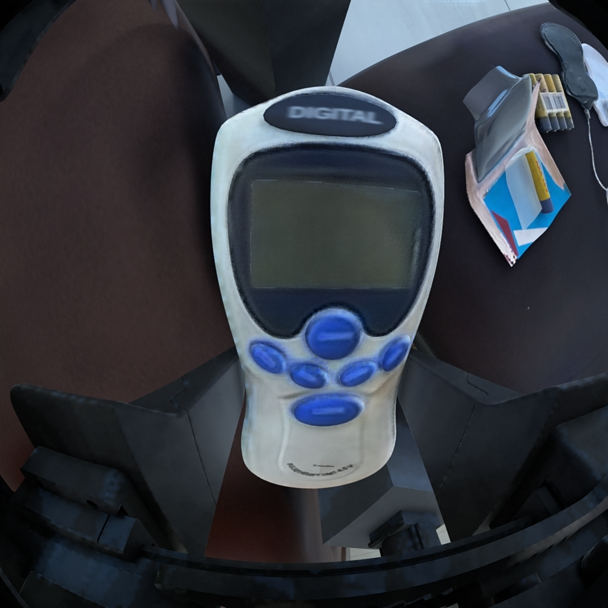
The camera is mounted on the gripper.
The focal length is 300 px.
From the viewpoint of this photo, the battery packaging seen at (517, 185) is 15 cm away.
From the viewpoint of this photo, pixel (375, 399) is 9 cm away.
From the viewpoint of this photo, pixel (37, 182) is 18 cm away.
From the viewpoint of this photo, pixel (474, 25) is 13 cm away.
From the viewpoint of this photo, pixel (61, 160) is 19 cm away.
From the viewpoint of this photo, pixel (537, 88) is 10 cm away.
